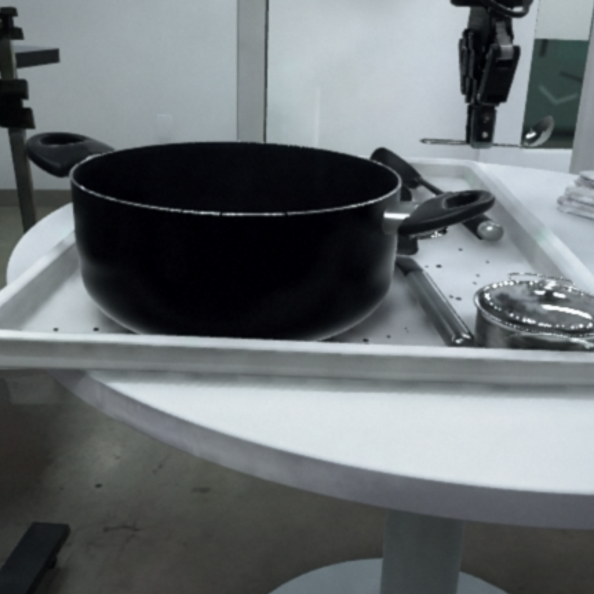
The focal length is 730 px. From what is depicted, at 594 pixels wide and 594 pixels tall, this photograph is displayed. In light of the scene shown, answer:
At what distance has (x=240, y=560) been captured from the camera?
1.33m

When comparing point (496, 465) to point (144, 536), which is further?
point (144, 536)

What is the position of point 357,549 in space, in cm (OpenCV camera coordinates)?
(11.4, 47.0, 135.9)

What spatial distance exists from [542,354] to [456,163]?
63.3 centimetres

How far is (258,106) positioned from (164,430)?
1.48 metres

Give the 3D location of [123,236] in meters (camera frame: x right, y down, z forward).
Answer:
(-0.109, -0.038, 0.466)

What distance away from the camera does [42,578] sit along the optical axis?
122.5cm

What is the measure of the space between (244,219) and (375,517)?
1.13 m

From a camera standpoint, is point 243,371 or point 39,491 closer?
point 243,371

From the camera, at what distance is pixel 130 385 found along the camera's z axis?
467 mm

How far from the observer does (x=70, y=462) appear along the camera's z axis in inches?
63.08

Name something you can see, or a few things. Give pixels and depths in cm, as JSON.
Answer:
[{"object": "black pot", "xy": [214, 240], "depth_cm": 44.6}]

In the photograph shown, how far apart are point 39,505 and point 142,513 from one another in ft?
0.67

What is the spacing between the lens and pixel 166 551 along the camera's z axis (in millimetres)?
1347

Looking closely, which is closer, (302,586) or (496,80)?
(496,80)

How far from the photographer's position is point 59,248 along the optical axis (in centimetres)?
63.0

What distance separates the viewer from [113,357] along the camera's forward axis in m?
0.47

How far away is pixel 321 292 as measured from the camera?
1.561 ft
